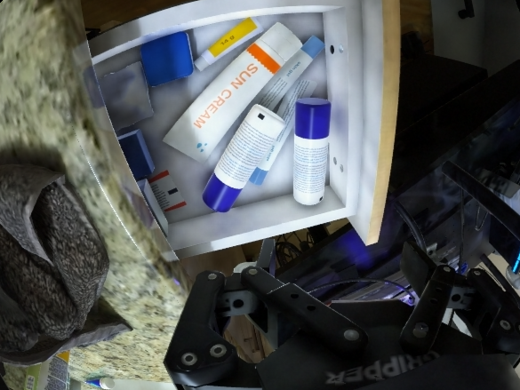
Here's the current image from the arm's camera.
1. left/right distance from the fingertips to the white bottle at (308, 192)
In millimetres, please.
17 to the left
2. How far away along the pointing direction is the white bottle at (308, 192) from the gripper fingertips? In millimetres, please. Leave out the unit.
115
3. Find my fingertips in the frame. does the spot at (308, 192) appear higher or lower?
higher
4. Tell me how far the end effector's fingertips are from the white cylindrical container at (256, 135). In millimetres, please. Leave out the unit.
125
